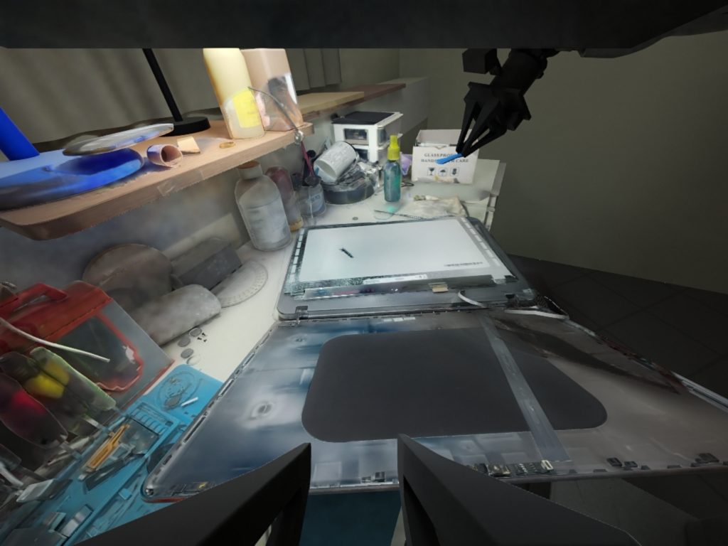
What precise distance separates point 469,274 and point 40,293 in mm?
489

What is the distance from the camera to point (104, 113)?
0.429 meters

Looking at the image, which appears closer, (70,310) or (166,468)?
(166,468)

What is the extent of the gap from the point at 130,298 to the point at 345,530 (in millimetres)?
388

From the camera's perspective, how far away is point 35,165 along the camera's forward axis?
0.238 metres

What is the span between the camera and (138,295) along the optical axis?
0.370m

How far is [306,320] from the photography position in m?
0.375

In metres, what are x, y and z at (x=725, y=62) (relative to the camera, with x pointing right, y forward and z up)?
(1.459, 1.039, 0.848)

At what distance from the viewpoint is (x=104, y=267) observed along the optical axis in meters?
0.327

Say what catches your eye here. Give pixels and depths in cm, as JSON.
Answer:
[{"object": "laptop screen panel", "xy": [448, 261], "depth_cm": 43.6}, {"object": "protractor", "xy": [225, 291], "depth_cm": 43.8}, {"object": "white printed cylinder", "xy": [348, 155], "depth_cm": 65.7}]

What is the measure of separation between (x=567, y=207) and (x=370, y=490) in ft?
6.451

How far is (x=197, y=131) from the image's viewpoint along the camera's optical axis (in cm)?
42.9

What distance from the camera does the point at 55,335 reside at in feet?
0.764

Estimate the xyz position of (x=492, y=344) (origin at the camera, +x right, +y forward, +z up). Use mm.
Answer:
(138, 278, -77)

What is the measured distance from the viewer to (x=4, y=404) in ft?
0.634

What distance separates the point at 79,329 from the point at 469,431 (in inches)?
13.97

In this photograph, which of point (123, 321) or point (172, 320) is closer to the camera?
point (123, 321)

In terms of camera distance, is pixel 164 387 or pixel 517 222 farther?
pixel 517 222
